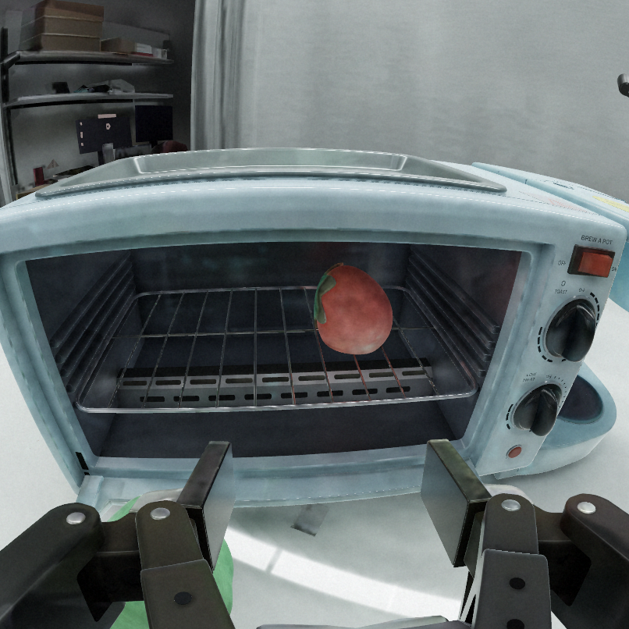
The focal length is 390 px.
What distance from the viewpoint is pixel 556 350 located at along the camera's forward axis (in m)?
0.178

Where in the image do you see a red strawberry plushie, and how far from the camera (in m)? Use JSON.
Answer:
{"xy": [348, 319], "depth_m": 0.225}

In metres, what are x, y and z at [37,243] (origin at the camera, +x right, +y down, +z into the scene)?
(-0.108, -0.030, 0.125)

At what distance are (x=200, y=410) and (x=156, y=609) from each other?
6.08 inches

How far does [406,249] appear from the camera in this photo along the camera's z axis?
33.0cm

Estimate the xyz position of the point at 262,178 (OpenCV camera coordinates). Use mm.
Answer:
(-21, -55, 151)

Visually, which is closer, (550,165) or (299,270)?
(299,270)

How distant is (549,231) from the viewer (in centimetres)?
15.1

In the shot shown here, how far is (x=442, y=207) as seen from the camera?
5.56 inches

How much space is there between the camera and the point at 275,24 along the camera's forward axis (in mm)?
888

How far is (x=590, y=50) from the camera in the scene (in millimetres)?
617

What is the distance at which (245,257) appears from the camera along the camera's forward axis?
1.037 ft

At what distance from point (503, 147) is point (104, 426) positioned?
0.980 meters

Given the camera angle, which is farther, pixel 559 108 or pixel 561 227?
pixel 559 108

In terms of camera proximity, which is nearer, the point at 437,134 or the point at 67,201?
the point at 67,201

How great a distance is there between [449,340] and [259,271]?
0.163m

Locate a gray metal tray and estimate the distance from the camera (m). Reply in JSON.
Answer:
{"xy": [200, 162], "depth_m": 0.263}

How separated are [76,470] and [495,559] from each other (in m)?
0.233

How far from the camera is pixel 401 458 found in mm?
222
